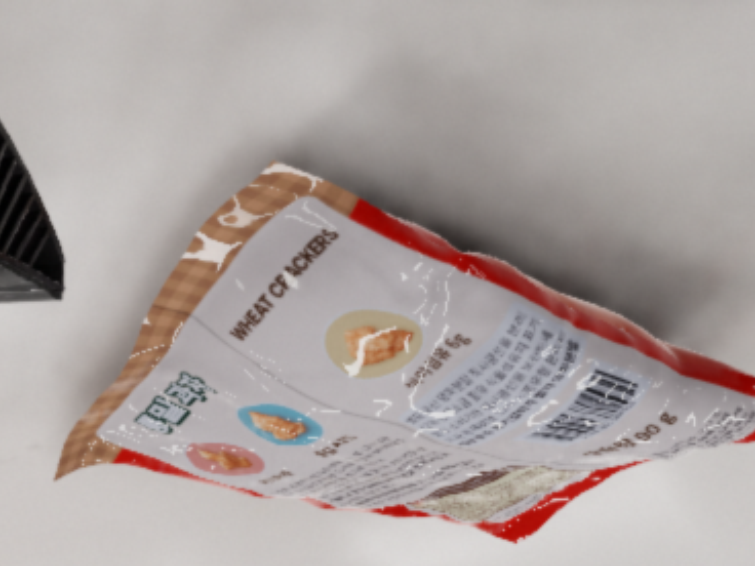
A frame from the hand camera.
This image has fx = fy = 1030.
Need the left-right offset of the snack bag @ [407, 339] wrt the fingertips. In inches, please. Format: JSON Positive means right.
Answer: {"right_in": 2.6}
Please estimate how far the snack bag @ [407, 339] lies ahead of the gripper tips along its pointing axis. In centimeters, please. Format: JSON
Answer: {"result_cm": 8.4}
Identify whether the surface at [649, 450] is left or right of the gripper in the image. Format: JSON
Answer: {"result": "right"}
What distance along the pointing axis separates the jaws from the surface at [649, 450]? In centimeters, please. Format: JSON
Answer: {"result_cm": 14.9}
